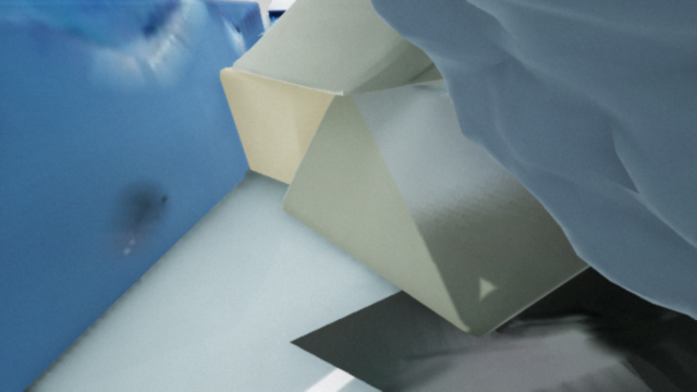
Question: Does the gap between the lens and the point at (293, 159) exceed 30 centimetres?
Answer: No

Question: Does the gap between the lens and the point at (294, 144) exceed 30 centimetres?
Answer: No

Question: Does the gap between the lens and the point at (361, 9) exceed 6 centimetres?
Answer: Yes

